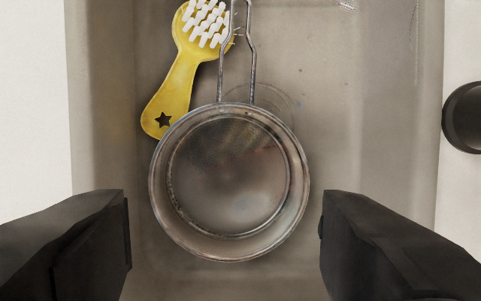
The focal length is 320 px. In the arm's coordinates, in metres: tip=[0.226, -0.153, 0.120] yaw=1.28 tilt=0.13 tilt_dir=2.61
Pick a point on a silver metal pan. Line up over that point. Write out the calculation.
Silver metal pan: at (254, 188)
Going straight down, the gripper lands at: (228, 171)
Offset right in the picture ≈ 0.018 m
Offset up in the picture ≈ -0.012 m
Picture right, in the arm's axes = (cos(yaw), sin(yaw)) = (cos(1.28), sin(1.28)) = (0.287, 0.958)
Picture up, in the arm's axes = (-sin(yaw), cos(yaw)) = (-0.958, 0.287)
Move = offset right × picture right + offset up × picture up = 0.018 × (0.287, 0.958) + (-0.012) × (-0.958, 0.287) = (0.017, 0.014) m
New position = tip + move = (0.226, -0.153) + (0.017, 0.014) = (0.243, -0.139) m
Length of the move = √(0.017² + 0.014²) = 0.022 m
Lined up already (within 0.02 m)? 0.022 ≥ 0.02, so no
